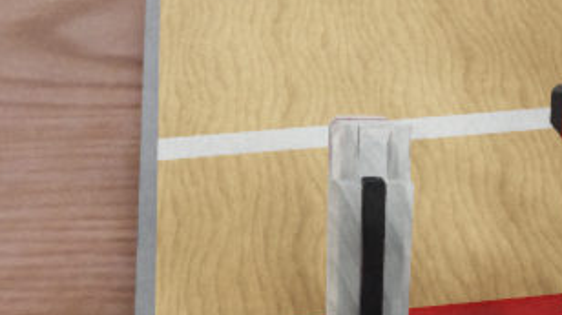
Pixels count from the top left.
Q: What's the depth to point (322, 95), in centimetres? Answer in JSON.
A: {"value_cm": 33.2}
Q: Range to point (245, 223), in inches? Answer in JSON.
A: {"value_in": 11.2}
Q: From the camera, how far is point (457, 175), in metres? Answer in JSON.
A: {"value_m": 0.298}
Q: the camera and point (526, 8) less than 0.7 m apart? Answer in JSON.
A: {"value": true}
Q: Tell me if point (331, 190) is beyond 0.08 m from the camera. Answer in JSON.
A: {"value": true}
